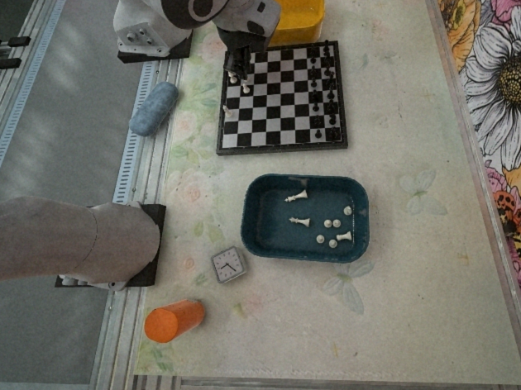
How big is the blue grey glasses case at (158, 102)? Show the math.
True size ≈ 16.3 cm
Edges: (136, 134), (172, 83)
Size in the image = √((172 − 136)² + (134 − 83)²) = 62 px
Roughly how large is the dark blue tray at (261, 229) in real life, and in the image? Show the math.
True size ≈ 24.5 cm
Edges: (242, 215), (369, 221)
Size in the image = √((369 − 242)² + (221 − 215)²) = 127 px
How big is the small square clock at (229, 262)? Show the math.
True size ≈ 6.1 cm
Edges: (214, 269), (243, 258)
Size in the image = √((243 − 214)² + (269 − 258)²) = 31 px
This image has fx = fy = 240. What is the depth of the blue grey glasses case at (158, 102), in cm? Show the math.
Depth = focal length × true size / size in the image = 240 × 16.3 / 62 = 63.1 cm
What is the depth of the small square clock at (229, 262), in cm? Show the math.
Depth = focal length × true size / size in the image = 240 × 6.1 / 31 = 47.2 cm
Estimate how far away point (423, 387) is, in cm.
43.5
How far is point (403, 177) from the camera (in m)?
0.54
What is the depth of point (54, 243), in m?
0.33
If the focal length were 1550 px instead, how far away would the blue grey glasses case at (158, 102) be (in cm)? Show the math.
Depth = focal length × true size / size in the image = 1550 × 16.3 / 62 = 407.5 cm
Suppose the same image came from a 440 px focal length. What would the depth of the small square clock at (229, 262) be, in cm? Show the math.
Depth = focal length × true size / size in the image = 440 × 6.1 / 31 = 86.6 cm
